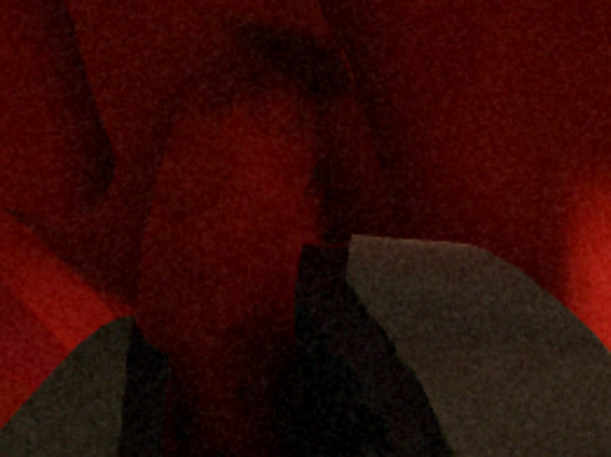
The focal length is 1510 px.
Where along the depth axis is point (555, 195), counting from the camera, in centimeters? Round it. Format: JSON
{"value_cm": 11}
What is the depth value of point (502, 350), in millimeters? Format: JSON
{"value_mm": 67}
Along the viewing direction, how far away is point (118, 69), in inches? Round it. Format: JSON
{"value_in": 4}
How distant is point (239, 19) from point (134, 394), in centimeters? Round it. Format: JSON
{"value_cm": 2}
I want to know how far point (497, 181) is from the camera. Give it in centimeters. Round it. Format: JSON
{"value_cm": 11}
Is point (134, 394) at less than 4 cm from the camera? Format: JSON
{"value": false}
